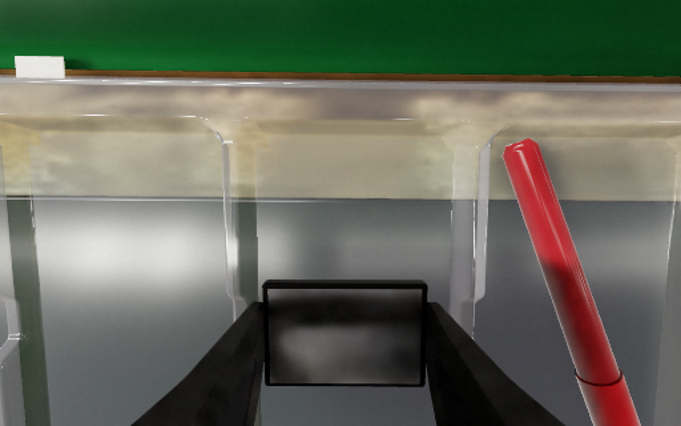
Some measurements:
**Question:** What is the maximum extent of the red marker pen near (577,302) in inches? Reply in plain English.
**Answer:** I'd put the red marker pen near (577,302) at 3.7 inches.

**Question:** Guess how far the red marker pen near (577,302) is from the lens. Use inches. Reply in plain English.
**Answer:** The red marker pen near (577,302) sits about 4.4 inches away.

